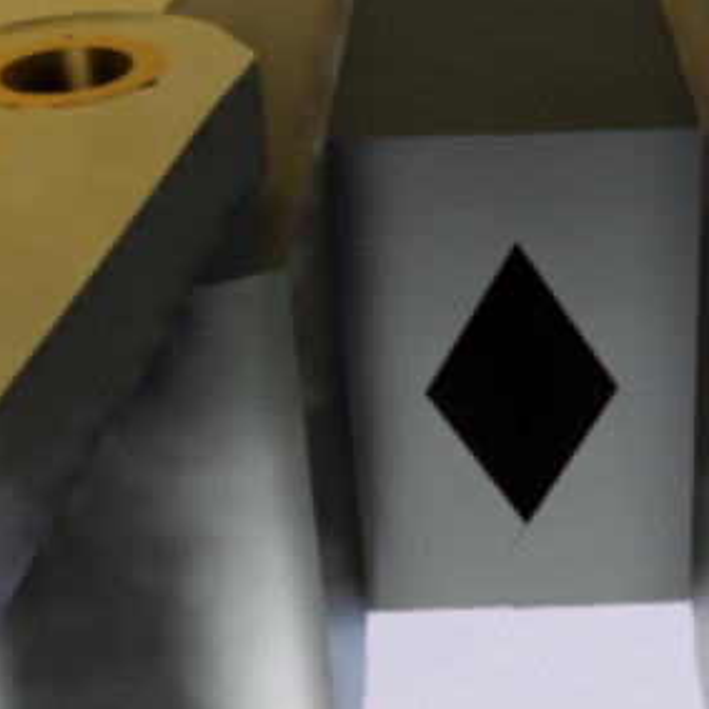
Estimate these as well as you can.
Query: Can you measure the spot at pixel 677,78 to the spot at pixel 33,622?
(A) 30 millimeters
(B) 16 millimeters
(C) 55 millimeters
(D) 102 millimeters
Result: A
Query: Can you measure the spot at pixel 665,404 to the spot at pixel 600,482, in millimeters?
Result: 4 millimeters
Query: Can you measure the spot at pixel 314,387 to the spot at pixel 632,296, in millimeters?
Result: 14 millimeters
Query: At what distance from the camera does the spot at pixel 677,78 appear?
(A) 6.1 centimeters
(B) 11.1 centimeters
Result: A
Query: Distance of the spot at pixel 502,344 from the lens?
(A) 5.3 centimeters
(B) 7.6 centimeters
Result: B
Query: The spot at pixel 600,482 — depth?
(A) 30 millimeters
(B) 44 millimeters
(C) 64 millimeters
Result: C
